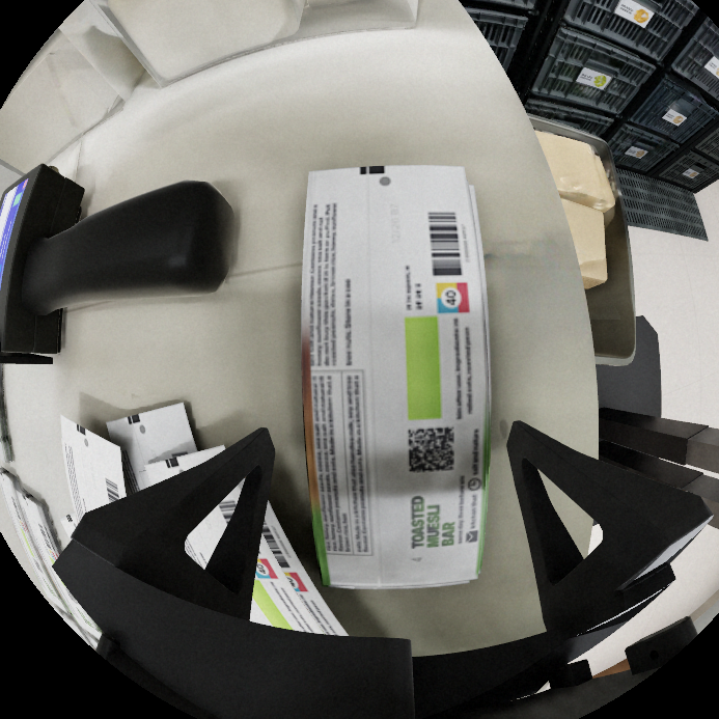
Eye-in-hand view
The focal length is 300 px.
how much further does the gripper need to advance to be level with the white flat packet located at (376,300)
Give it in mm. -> 41 millimetres.
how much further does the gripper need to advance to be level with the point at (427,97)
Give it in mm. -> 130 millimetres.
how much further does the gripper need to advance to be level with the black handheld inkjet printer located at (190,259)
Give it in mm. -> 31 millimetres.
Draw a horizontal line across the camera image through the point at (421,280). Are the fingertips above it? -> No.
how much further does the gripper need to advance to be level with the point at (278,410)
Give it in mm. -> 33 millimetres.
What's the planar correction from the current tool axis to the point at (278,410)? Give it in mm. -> Left 56 millimetres and down 14 millimetres.
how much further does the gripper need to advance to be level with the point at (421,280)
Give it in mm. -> 45 millimetres.
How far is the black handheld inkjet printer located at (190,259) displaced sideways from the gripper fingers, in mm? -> Left 85 millimetres.
